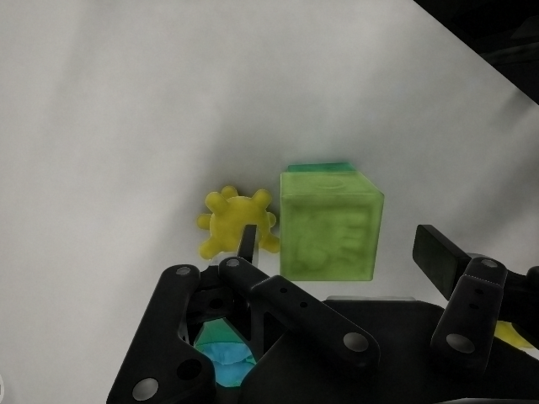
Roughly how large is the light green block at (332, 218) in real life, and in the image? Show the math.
Real size ≈ 7.1 cm
Opposite edges: (332, 171), (332, 280)
Apparent size = 280 - 171 = 109 px
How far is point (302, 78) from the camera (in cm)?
23.2
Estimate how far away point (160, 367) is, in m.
0.071
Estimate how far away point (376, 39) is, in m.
0.222
